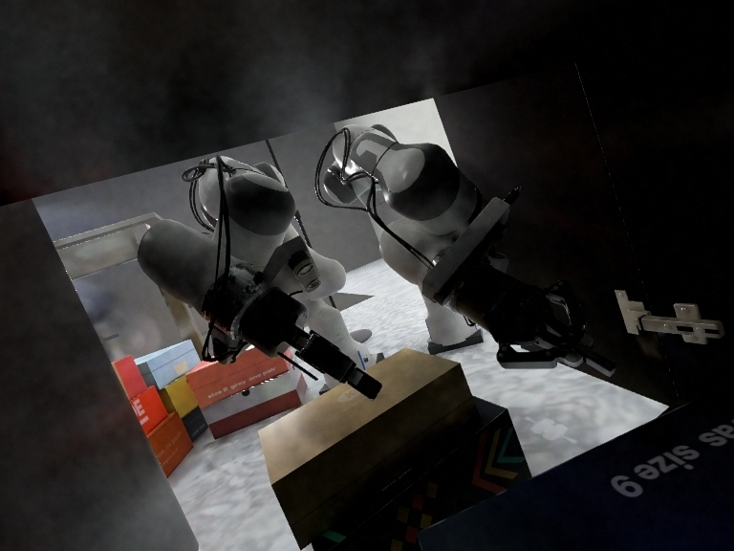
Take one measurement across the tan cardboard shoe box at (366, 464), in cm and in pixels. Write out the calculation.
Real size ≈ 28.2 cm
Endpoints: (285, 518), (472, 396)
Size in pixels = √((472 - 285)² + (518 - 396)²) = 223 px
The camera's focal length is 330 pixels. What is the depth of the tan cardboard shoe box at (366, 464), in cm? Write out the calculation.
Depth = focal length × real size / size in pixels = 330 × 28.2 / 223 = 41.7 cm
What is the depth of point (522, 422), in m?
0.600
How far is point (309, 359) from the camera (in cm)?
33.9
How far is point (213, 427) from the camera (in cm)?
104.1
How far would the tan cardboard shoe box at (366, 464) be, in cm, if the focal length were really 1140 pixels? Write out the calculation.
Depth = focal length × real size / size in pixels = 1140 × 28.2 / 223 = 144.2 cm
